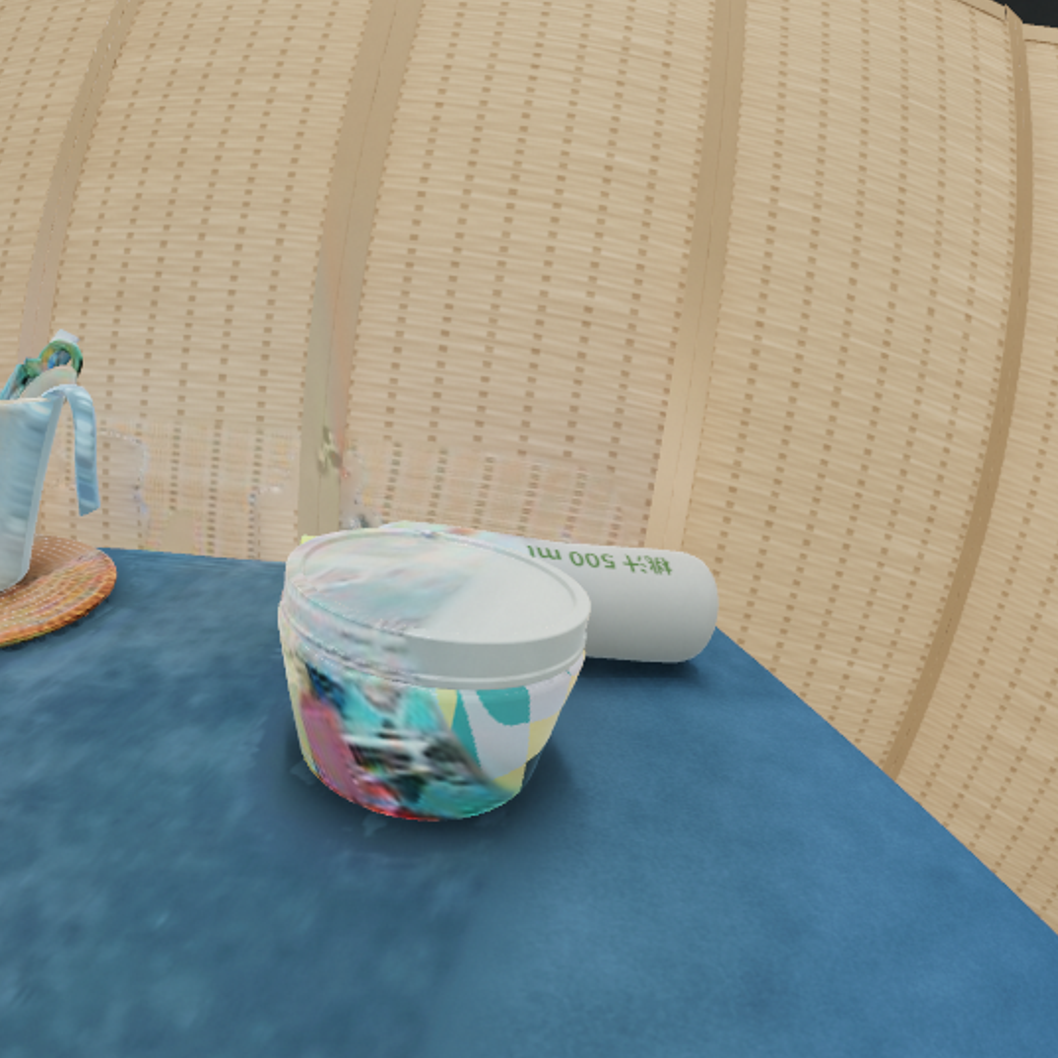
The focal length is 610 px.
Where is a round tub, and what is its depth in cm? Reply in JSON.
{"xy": [469, 739], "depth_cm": 17.1}
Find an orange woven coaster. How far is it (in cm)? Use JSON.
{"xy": [6, 621], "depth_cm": 20.8}
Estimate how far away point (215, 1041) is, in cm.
9.5
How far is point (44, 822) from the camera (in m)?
0.131
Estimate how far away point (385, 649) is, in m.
0.157
